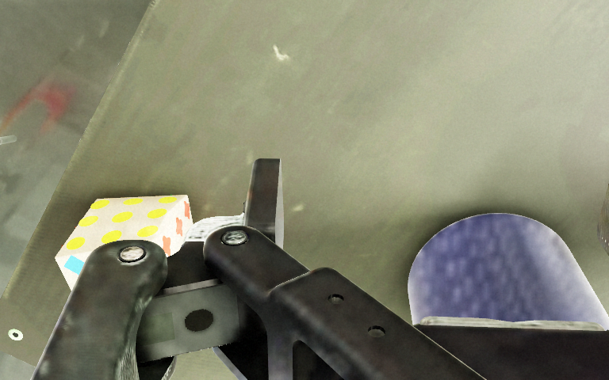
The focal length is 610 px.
In camera coordinates, point (566,146) has a depth of 301 millimetres.
Straight-line range from the fingertips to point (157,57): 172 millimetres.
The forward offset of point (196,92) from the gripper's fingertips along the gripper's axis is 130 millimetres.
Taken left-right from the claw, point (566,146) is located 88 millimetres to the right.
